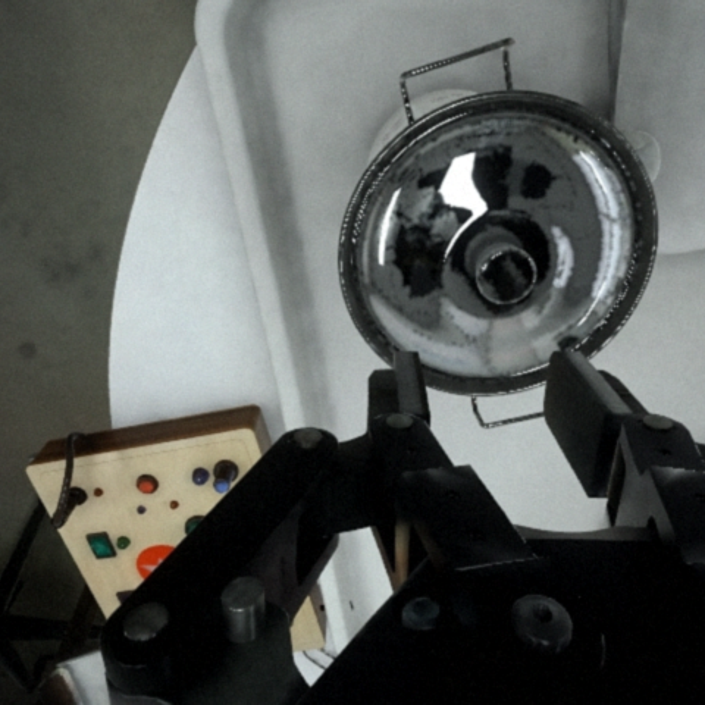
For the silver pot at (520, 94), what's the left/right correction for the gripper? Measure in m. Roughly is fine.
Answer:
0.01 meters to the right.
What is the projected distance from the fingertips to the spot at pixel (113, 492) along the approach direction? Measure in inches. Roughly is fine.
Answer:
Around 6 inches.
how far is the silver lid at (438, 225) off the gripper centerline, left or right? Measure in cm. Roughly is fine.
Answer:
1 centimeter to the left.
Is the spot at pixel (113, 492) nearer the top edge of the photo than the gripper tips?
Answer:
No.
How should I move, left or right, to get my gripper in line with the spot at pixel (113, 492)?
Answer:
Left.
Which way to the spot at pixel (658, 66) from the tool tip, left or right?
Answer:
Right.
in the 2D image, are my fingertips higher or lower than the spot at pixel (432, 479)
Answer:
In the 2D image, the fingertips appear higher than the spot at pixel (432, 479).
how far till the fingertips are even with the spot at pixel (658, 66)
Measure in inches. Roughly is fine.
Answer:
Around 6 inches.
